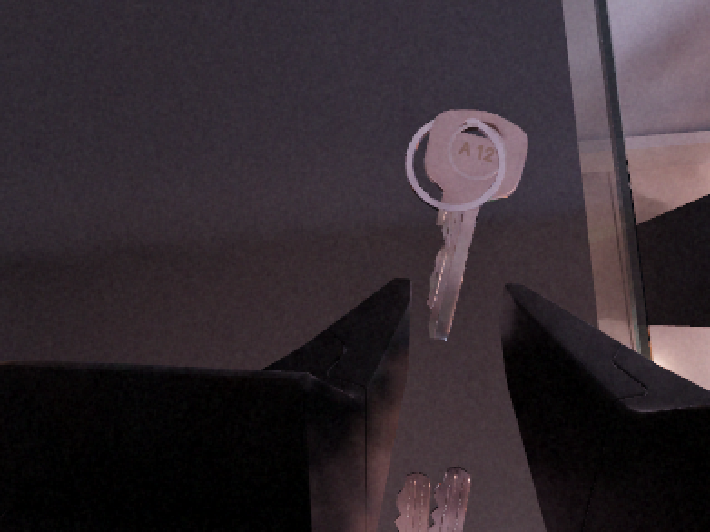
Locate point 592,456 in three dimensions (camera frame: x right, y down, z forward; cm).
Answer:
(3.1, 2.5, 6.2)

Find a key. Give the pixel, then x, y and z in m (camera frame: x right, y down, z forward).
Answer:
(474, 178), at (0.031, -0.022, 0.122)

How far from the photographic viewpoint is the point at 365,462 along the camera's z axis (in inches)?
2.61

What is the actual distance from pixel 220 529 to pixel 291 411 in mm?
14

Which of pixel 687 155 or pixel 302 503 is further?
pixel 687 155

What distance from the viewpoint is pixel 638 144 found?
61.1cm

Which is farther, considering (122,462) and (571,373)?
(571,373)

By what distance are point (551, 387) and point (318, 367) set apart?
3.8 cm

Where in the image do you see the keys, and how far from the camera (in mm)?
[413, 516], 117 mm

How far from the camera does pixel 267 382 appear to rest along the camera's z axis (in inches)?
1.49

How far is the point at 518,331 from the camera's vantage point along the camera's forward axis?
9.1cm

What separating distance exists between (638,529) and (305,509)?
3.7 cm

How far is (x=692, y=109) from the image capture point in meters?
0.530

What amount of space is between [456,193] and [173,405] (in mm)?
96

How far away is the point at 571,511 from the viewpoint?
7.0 centimetres

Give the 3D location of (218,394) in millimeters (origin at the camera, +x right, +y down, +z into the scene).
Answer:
(-10, 10, 39)

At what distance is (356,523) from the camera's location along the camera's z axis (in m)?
0.064

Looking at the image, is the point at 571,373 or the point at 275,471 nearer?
the point at 275,471

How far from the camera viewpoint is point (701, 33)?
37.4 centimetres
